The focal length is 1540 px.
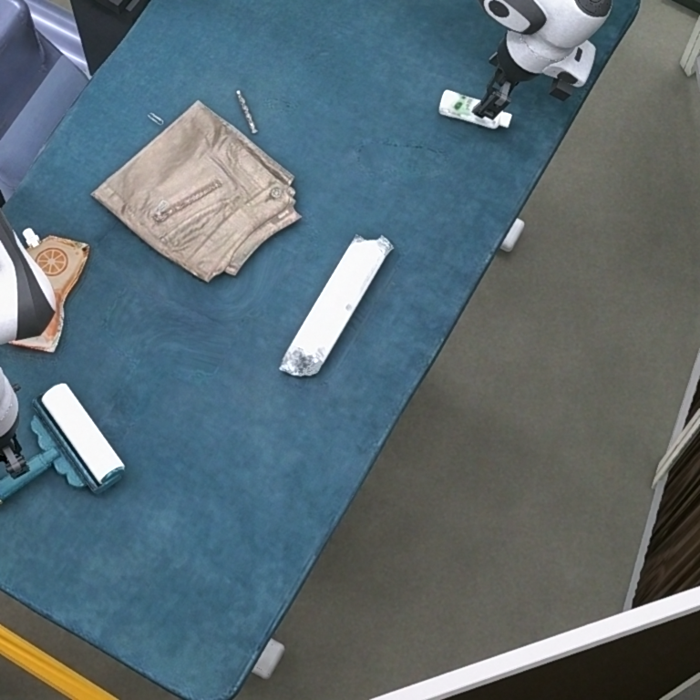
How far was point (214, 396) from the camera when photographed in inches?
90.23

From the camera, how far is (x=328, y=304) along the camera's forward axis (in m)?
2.304

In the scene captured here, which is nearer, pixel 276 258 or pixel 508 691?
pixel 508 691

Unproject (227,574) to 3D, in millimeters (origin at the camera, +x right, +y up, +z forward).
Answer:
(-175, -320, 2198)

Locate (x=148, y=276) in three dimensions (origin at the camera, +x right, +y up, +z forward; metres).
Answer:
(-0.309, 0.112, 2.358)

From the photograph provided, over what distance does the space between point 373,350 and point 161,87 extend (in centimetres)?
56.2

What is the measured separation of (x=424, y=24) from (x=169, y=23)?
0.417 m

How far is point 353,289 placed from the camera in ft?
7.598

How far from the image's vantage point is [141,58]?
249.3cm

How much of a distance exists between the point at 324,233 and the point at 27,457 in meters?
0.563

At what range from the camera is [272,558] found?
2208 mm

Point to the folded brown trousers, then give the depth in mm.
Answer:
(206, 168), 2397 mm

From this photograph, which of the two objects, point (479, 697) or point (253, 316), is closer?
point (479, 697)

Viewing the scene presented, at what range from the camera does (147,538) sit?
7.266 ft

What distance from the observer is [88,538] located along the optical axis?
221.3cm

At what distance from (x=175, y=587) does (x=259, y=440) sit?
24.7 cm

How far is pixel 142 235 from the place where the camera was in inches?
92.82

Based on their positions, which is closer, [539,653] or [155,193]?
[539,653]
